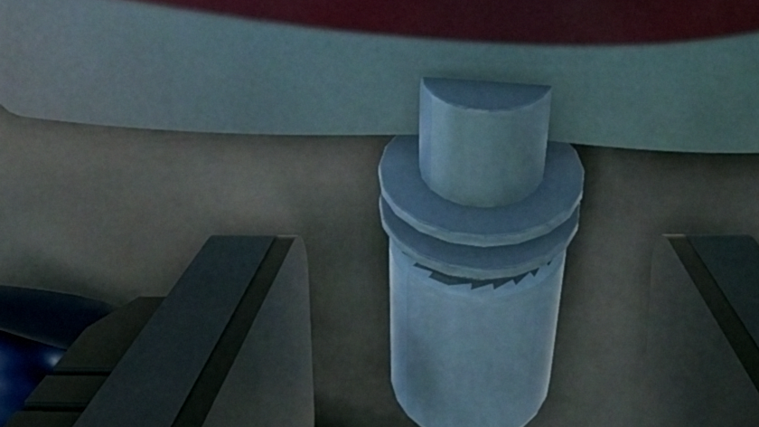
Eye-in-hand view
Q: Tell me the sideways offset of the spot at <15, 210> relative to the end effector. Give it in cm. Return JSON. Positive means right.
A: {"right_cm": -4.4}
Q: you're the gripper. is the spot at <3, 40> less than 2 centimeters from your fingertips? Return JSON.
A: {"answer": false}
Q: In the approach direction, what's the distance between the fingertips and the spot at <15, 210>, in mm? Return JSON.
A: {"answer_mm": 21}
